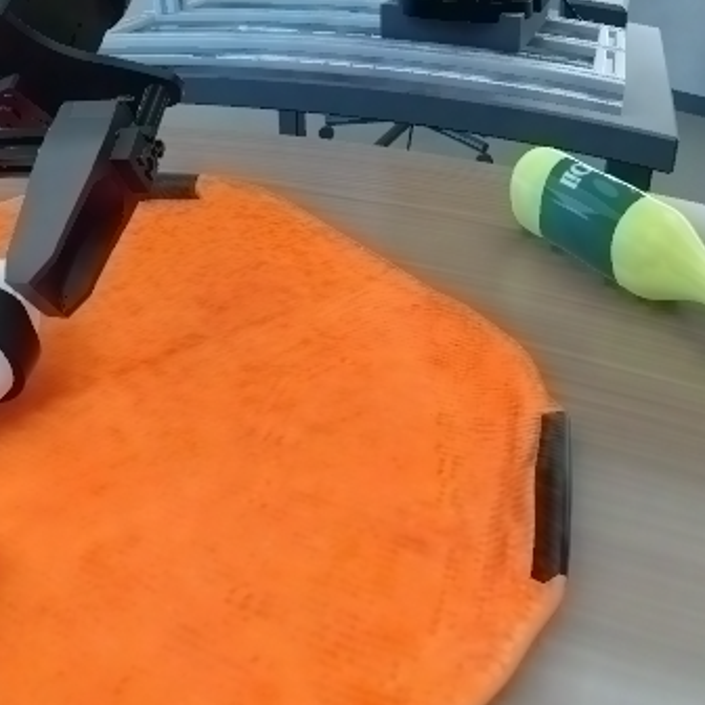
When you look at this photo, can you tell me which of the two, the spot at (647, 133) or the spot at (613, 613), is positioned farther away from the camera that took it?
spot at (647, 133)
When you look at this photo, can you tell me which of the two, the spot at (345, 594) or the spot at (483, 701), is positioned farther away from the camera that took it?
spot at (345, 594)
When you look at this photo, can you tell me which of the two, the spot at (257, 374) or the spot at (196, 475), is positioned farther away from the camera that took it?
spot at (257, 374)
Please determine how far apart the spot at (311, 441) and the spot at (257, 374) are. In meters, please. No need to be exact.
0.03
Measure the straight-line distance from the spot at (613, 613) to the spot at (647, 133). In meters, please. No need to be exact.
0.31
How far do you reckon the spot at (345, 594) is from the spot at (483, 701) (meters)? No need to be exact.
0.04
